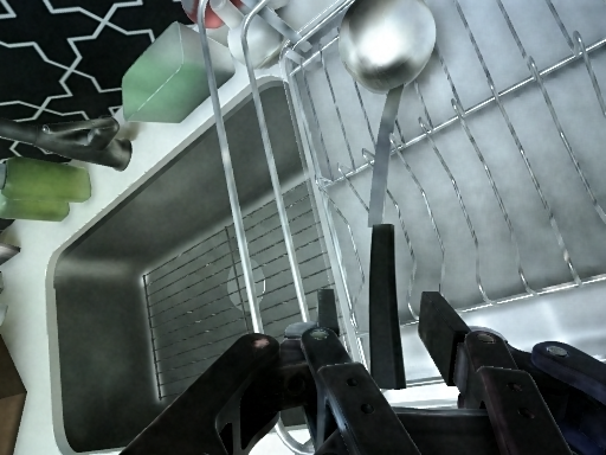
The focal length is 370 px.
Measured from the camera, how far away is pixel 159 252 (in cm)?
91.8

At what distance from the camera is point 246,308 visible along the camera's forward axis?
75.3 cm

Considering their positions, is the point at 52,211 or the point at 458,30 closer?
the point at 458,30

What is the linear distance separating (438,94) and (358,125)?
7.8 cm

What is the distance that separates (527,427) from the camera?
7.5 centimetres

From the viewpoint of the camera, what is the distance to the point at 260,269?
73.9 centimetres

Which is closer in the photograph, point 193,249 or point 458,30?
point 458,30

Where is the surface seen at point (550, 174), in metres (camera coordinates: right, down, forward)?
(0.176, -0.037, 0.265)

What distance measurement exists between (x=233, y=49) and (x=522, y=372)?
16.68 inches

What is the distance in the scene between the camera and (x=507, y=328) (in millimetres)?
273

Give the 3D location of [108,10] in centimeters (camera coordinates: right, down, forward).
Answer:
(-25.6, -28.6, 49.2)

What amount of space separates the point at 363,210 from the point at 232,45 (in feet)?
0.788

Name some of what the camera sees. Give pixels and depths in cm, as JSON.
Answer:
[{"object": "ladle", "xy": [404, 33], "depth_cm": 28.0}, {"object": "silver wire dish rack", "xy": [569, 284], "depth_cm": 23.0}, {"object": "green soap bottle", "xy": [72, 190], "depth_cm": 68.0}, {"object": "green block", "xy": [180, 75], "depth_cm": 45.6}]

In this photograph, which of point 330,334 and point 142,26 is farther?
point 142,26

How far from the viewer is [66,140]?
561mm

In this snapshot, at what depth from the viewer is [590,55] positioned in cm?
25.7

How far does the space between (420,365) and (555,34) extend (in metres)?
0.270

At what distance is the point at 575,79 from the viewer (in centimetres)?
26.1
